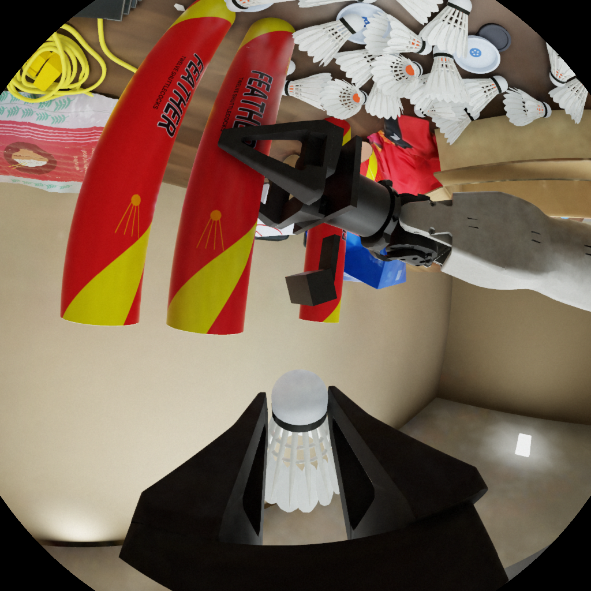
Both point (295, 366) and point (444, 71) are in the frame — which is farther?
point (295, 366)

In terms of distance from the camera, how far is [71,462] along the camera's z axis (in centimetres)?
57.8

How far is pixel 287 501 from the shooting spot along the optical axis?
9.2 centimetres

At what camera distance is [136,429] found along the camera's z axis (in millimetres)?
817

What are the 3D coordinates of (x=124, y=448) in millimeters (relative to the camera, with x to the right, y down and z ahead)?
(-769, 688, 768)

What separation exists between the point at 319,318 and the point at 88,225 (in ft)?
0.915

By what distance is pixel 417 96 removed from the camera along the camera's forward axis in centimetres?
20.6

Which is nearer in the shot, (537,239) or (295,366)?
(537,239)

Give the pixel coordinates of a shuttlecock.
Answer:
(299, 389)

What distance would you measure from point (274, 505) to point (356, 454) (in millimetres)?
1994

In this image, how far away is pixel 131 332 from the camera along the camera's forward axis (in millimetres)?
826

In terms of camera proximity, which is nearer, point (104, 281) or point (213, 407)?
point (104, 281)

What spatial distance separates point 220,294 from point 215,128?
122 millimetres

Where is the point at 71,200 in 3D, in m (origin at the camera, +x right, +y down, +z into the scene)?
(-0.858, -0.364, 0.615)

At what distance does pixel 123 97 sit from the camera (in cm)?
10.1

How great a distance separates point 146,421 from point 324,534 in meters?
1.355

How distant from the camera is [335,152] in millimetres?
150

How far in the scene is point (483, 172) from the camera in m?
0.218
